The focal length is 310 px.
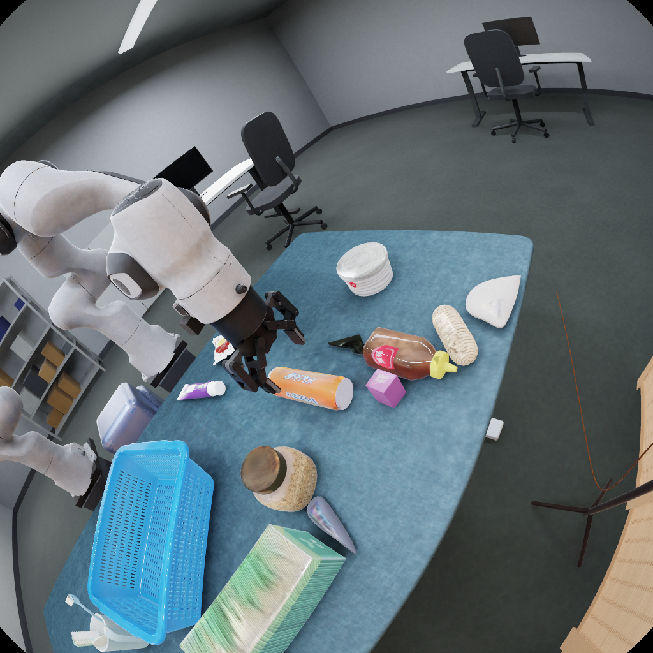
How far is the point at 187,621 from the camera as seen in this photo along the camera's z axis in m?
0.277

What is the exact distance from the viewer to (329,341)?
0.591 m

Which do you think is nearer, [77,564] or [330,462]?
[330,462]

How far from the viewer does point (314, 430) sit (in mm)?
476

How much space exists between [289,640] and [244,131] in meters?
2.390

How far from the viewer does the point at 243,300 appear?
36.0 cm

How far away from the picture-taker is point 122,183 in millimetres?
359

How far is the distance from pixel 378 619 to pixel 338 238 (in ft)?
2.757

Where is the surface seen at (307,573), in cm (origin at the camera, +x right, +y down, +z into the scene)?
(-2.1, 26.7, 25.5)

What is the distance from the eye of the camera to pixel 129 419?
0.772 metres

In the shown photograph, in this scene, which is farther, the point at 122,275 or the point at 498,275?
the point at 498,275

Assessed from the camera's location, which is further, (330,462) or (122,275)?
(330,462)

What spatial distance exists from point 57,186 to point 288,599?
616 millimetres

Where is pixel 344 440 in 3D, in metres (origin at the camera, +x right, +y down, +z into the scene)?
(0.027, 0.172, 0.439)

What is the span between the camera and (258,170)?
78.46 inches

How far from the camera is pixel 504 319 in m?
0.414

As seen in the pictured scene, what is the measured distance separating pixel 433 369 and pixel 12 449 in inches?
41.79
